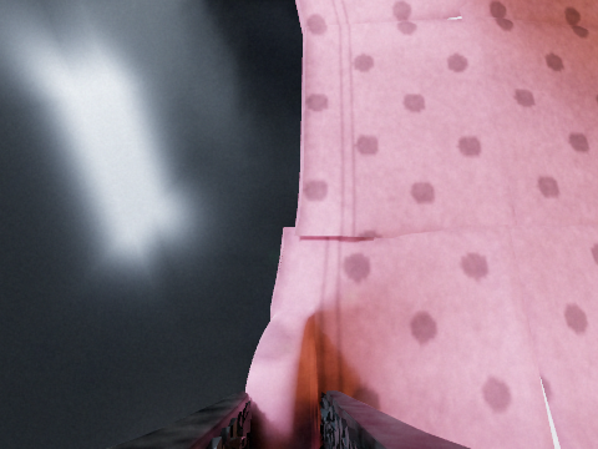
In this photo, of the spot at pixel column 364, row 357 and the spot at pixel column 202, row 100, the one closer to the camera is the spot at pixel column 364, row 357.
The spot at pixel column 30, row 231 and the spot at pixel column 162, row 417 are 11 inches apart.
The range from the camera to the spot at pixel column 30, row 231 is 14 inches.
